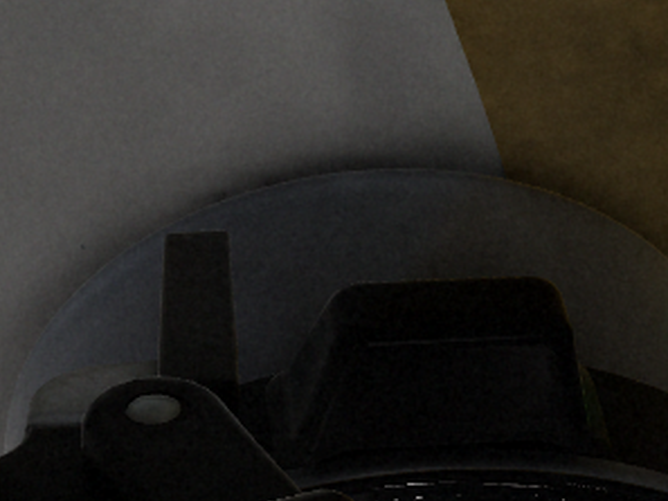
the surface at (68, 21) depth - 0.199 m
the surface at (214, 102) distance from the surface at (651, 149) - 0.066 m
the surface at (221, 284) vs the surface at (381, 68) farther - the surface at (381, 68)
the surface at (156, 104) camera range - 0.209 m
the surface at (214, 102) depth (from camera) - 0.210 m
